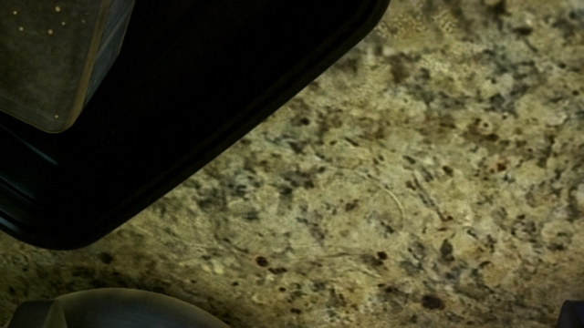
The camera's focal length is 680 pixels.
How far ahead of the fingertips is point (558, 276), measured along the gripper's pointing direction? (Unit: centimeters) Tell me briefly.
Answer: About 15.4 cm, forward only.
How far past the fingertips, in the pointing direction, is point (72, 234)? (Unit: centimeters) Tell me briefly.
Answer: 14.8 cm.
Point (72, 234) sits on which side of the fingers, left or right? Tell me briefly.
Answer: Left, that's it.
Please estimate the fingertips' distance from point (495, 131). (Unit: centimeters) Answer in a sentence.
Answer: I estimate 18.6 cm.
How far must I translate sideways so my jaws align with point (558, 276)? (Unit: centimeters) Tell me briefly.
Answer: Best guess: 12.8 cm right.
